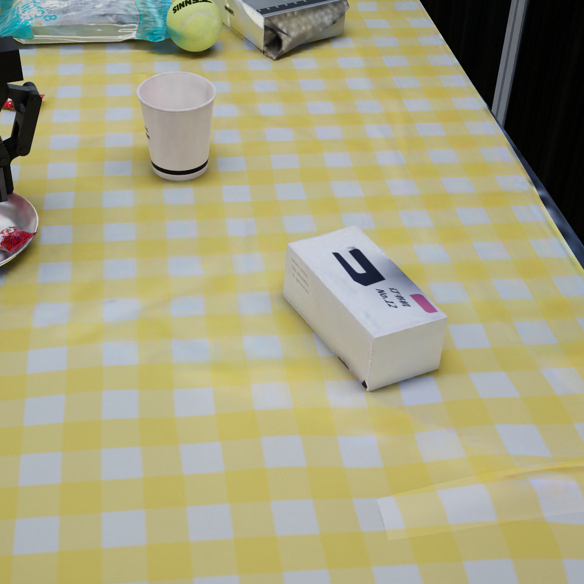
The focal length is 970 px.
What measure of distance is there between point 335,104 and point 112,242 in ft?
1.108

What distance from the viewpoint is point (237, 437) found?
68.6cm

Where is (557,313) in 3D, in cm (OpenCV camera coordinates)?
(22.1, 1.8, 80.5)

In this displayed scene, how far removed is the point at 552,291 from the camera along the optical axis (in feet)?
2.715

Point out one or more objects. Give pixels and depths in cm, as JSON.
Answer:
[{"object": "white paper cup", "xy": [182, 103], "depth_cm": 95.5}, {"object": "red wrapped candy", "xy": [17, 241], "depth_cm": 83.1}, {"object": "small white box", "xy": [362, 327], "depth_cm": 70.6}, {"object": "yellow green tennis ball", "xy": [205, 20], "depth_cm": 111.7}]

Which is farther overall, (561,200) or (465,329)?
(561,200)

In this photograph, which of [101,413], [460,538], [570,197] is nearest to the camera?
[460,538]

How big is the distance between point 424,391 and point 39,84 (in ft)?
1.988

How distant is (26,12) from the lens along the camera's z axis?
114.8cm

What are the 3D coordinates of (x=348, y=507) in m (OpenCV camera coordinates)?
(0.037, 0.143, 0.642)

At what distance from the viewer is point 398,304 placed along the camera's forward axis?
72.3 cm

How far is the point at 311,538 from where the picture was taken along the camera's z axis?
622 mm

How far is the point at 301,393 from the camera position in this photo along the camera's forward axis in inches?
28.46

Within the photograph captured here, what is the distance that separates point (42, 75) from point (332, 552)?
27.90 inches

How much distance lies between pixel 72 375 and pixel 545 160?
1.272m

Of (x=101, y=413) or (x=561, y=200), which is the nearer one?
(x=101, y=413)

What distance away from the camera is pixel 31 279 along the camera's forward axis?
2.677ft

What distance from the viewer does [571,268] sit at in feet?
2.800
